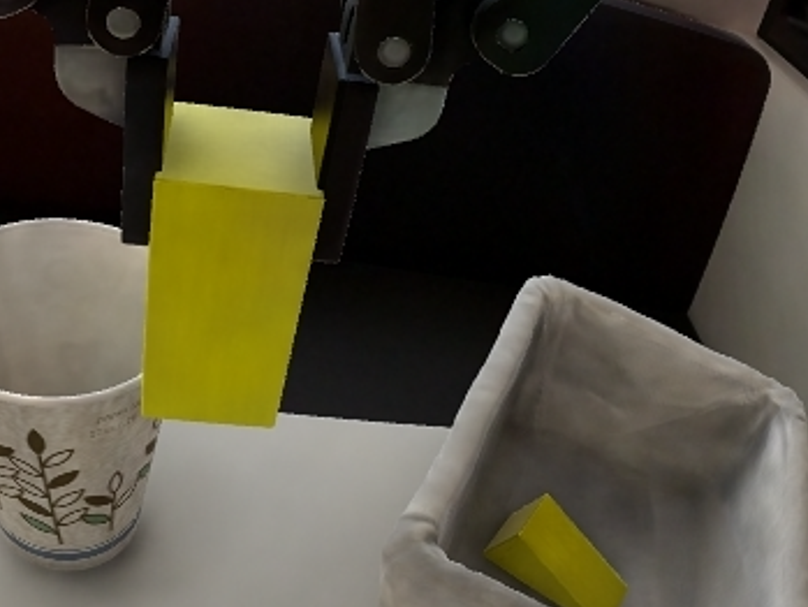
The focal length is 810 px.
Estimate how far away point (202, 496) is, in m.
0.328
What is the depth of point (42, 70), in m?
0.800
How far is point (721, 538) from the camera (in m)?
0.306
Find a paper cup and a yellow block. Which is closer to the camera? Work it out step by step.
Paper cup: pixel (26, 376), depth ≈ 29.9 cm
Yellow block: pixel (246, 179), depth ≈ 13.7 cm
Comparison: 13.7 < 29.9
Closer to the camera: yellow block
